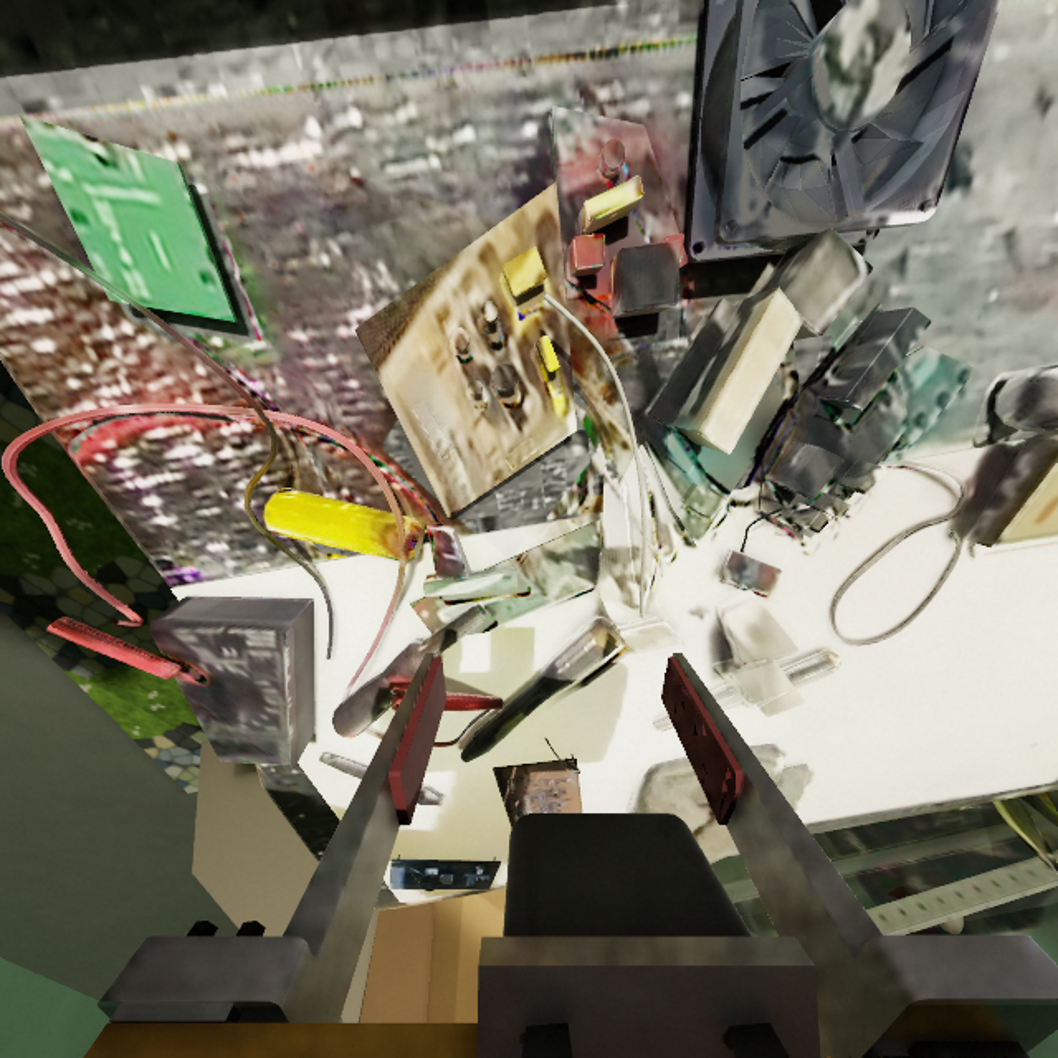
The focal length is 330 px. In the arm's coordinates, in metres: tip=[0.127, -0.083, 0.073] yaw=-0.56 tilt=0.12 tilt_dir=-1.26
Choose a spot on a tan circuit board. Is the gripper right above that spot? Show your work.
Tan circuit board: pixel (442, 367)
Spot straight below the gripper: (534, 580)
Gap right in the picture ~ -0.040 m
Gap up in the picture ~ 0.111 m
Picture right, in the arm's axes = (cos(yaw), sin(yaw)) = (cos(-0.56), sin(-0.56)) = (0.847, -0.531)
Picture up, in the arm's axes = (-sin(yaw), cos(yaw)) = (0.531, 0.847)
Move = gap right * picture right + gap up * picture up = -0.040 * (0.847, -0.531) + 0.111 * (0.531, 0.847) = (0.025, 0.115) m
Goal = tip + move = (0.127, -0.083) + (0.025, 0.115) = (0.152, 0.032) m
Distance to move = sqrt(0.025**2 + 0.115**2) = 0.118 m
Lined up (within 0.02 m)? 0.118 >= 0.02, so no
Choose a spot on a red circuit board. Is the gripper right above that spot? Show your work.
Red circuit board: pixel (630, 222)
Spot straight below the gripper: (534, 580)
Gap right in the picture ~ 0.038 m
Gap up in the picture ~ 0.162 m
Picture right, in the arm's axes = (cos(yaw), sin(yaw)) = (cos(-0.56), sin(-0.56)) = (0.847, -0.531)
Picture up, in the arm's axes = (-sin(yaw), cos(yaw)) = (0.531, 0.847)
Move = gap right * picture right + gap up * picture up = 0.038 * (0.847, -0.531) + 0.162 * (0.531, 0.847) = (0.118, 0.117) m
Goal = tip + move = (0.127, -0.083) + (0.118, 0.117) = (0.245, 0.034) m
Distance to move = sqrt(0.118**2 + 0.117**2) = 0.166 m
Lined up (within 0.02 m)? 0.166 >= 0.02, so no
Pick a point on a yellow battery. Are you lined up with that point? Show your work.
Yellow battery: pixel (298, 516)
Spot straight below the gripper: (534, 580)
Gap right in the picture ~ -0.108 m
Gap up in the picture ~ 0.050 m
Picture right, in the arm's axes = (cos(yaw), sin(yaw)) = (cos(-0.56), sin(-0.56)) = (0.847, -0.531)
Picture up, in the arm's axes = (-sin(yaw), cos(yaw)) = (0.531, 0.847)
Move = gap right * picture right + gap up * picture up = -0.108 * (0.847, -0.531) + 0.050 * (0.531, 0.847) = (-0.065, 0.100) m
Goal = tip + move = (0.127, -0.083) + (-0.065, 0.100) = (0.062, 0.017) m
Distance to move = sqrt((-0.065)**2 + 0.100**2) = 0.119 m
Lined up (within 0.02 m)? 0.119 >= 0.02, so no
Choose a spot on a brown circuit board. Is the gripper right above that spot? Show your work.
Brown circuit board: pixel (518, 795)
Spot straight below the gripper: (534, 580)
Gap right in the picture ~ -0.013 m
Gap up in the picture ~ -0.211 m
Picture right, in the arm's axes = (cos(yaw), sin(yaw)) = (cos(-0.56), sin(-0.56)) = (0.847, -0.531)
Picture up, in the arm's axes = (-sin(yaw), cos(yaw)) = (0.531, 0.847)
Move = gap right * picture right + gap up * picture up = -0.013 * (0.847, -0.531) + (-0.211) * (0.531, 0.847) = (-0.123, -0.172) m
Goal = tip + move = (0.127, -0.083) + (-0.123, -0.172) = (0.004, -0.255) m
Distance to move = sqrt((-0.123)**2 + (-0.172)**2) = 0.211 m
Lined up (within 0.02 m)? 0.211 >= 0.02, so no
